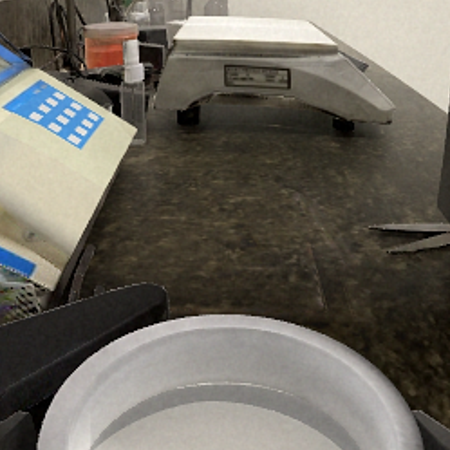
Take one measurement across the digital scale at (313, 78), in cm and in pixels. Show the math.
Physical size ~ 26.6 cm
Edge pixels: (157, 83), (388, 98)
Apparent size = sqrt((388 - 157)**2 + (98 - 83)**2) = 231 px
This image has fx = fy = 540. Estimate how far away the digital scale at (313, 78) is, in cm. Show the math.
Distance from the camera = focal length * physical size / apparent size = 540 * 26.6 / 231 = 62.2 cm
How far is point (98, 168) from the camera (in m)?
0.404
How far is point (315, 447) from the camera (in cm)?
14.0
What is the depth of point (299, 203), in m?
0.448
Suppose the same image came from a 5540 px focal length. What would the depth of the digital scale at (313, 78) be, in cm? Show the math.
Distance from the camera = focal length * physical size / apparent size = 5540 * 26.6 / 231 = 637.9 cm
